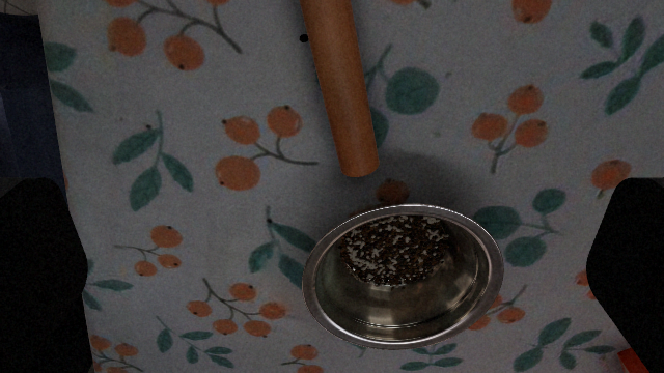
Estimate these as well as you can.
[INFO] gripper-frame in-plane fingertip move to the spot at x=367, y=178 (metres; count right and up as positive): [0.024, -0.106]
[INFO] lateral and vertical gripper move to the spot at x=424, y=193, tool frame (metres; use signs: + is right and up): [0.065, -0.118]
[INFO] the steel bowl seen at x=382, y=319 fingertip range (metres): 0.274
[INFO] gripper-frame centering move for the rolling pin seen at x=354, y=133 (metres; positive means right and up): [0.012, -0.059]
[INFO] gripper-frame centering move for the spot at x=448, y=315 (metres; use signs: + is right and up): [0.086, -0.204]
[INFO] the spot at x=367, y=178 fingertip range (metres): 0.222
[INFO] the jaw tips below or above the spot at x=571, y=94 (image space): below
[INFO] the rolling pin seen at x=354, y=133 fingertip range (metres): 0.178
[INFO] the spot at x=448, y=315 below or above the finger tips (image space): below
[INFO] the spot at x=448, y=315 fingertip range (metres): 0.273
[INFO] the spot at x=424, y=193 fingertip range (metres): 0.237
